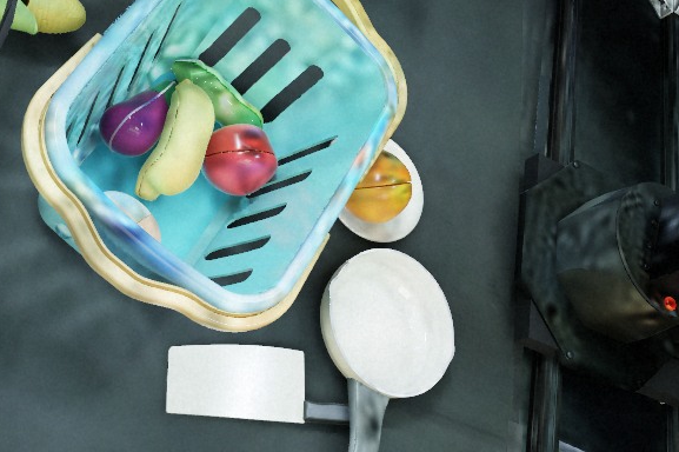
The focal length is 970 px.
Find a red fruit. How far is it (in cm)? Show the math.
Pixel: (241, 167)
Endpoints: (202, 173), (275, 173)
Size in pixels = 275 - 202 = 73 px
Actual size ≈ 5.3 cm
Depth = focal length · actual size / size in pixels = 970 · 5.3 / 73 = 70.4 cm
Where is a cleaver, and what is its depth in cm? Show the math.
Pixel: (264, 387)
Endpoints: (256, 420), (261, 346)
Size in pixels = √((261 - 256)² + (420 - 346)²) = 74 px
Actual size ≈ 5.3 cm
Depth = focal length · actual size / size in pixels = 970 · 5.3 / 74 = 69.5 cm
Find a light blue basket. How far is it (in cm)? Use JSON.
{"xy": [321, 31], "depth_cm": 69.5}
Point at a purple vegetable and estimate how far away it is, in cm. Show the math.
Pixel: (131, 137)
Endpoints: (133, 96), (156, 143)
Size in pixels = √((156 - 133)² + (143 - 96)²) = 52 px
Actual size ≈ 3.7 cm
Depth = focal length · actual size / size in pixels = 970 · 3.7 / 52 = 69.0 cm
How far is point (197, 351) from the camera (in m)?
0.68
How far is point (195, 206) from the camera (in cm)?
71.5
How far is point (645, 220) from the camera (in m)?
0.84
